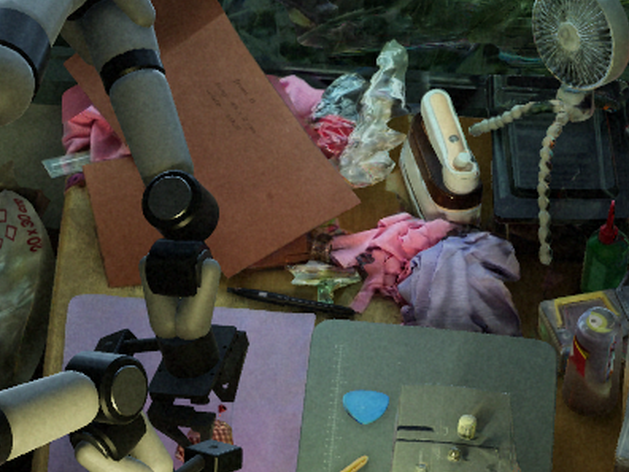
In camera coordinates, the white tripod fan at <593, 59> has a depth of 4.59 m.
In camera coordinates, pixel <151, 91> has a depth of 4.34 m.
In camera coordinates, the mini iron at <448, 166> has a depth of 4.66 m.
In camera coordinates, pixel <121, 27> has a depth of 4.37 m.
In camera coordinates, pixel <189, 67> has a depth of 4.76 m.
